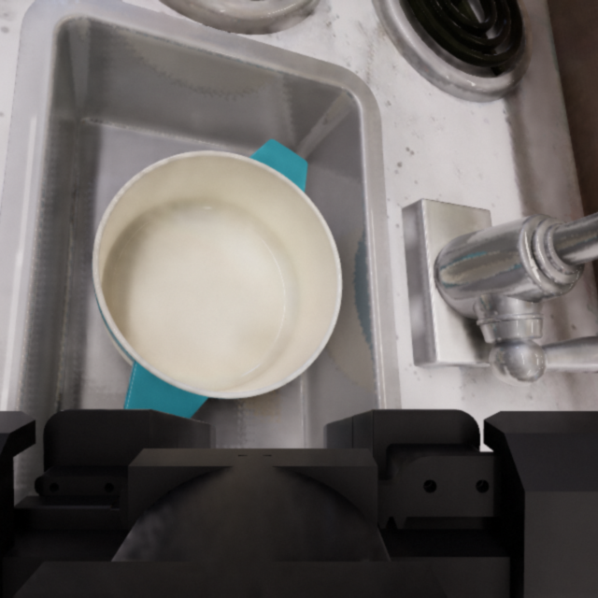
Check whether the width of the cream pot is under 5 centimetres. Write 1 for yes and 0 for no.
0
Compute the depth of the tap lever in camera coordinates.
roughly 22.1 centimetres
